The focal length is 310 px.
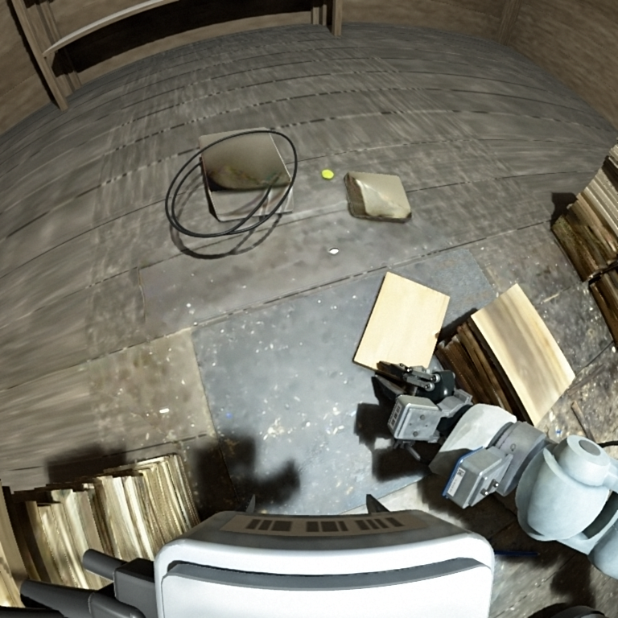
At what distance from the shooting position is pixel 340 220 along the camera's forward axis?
2.033 feet

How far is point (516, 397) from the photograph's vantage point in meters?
0.32

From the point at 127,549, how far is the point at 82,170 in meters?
1.04

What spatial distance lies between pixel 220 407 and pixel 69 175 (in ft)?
3.09

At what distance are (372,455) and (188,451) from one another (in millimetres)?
285

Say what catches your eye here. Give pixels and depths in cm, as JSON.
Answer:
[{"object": "beige block", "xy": [376, 187], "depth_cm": 62.3}, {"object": "wooden board", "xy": [527, 340], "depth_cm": 34.4}]

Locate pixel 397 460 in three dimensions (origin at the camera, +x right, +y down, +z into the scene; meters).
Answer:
(0.132, 0.225, 0.407)

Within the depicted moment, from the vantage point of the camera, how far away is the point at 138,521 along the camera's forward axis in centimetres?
21.6

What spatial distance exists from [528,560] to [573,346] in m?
0.45

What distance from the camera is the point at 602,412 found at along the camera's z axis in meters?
0.43

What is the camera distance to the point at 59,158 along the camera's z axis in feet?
2.62

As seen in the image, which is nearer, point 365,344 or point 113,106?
point 365,344

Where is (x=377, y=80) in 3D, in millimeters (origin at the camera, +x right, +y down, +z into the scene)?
(267, -887, 947)

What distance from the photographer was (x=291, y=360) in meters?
0.47

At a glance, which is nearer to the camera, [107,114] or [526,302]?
[526,302]

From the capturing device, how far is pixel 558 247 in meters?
0.61

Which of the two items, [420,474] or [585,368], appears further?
[585,368]

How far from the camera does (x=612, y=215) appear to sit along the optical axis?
0.43 metres
